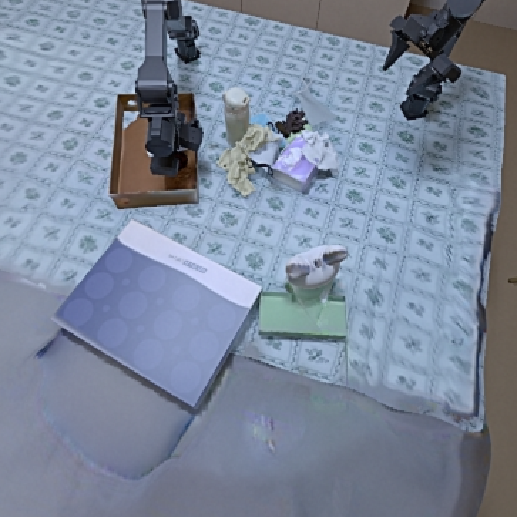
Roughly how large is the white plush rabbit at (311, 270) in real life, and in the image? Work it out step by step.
Actual size ≈ 13.0 cm
Opposite edges: (299, 297), (323, 245)
Size in pixels = √((323 − 299)² + (297 − 245)²) = 57 px
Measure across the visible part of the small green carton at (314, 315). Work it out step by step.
Actual size ≈ 19.1 cm
Opposite edges: (259, 312), (345, 317)
Size in pixels = √((345 − 259)² + (317 − 312)²) = 86 px
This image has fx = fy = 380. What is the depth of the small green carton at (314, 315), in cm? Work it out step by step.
Distance = focal length × actual size ÷ size in pixels = 380 × 19.1 ÷ 86 = 84.4 cm
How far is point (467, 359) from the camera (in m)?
0.834
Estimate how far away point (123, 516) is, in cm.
68.8
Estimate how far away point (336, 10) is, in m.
2.057
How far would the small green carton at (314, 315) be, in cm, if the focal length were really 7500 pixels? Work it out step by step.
Distance = focal length × actual size ÷ size in pixels = 7500 × 19.1 ÷ 86 = 1665.7 cm
